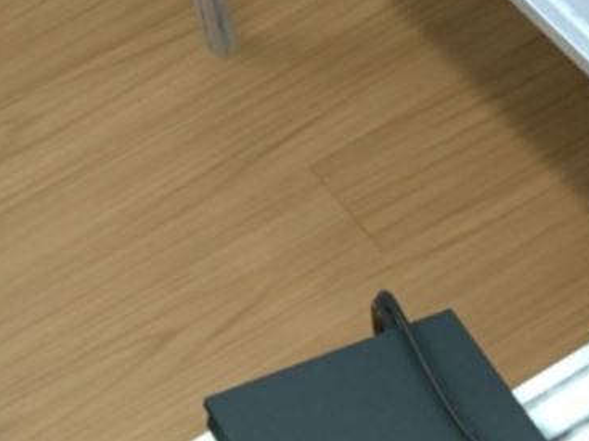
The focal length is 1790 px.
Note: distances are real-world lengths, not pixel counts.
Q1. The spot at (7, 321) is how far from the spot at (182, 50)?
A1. 0.54 metres

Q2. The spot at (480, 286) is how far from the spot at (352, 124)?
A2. 0.35 metres

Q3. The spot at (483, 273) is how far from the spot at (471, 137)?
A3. 0.24 metres

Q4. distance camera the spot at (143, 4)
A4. 2.81 metres

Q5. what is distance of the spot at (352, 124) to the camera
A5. 2.60 metres

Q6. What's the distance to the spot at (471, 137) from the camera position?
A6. 2.56 metres

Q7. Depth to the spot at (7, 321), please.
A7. 2.46 metres

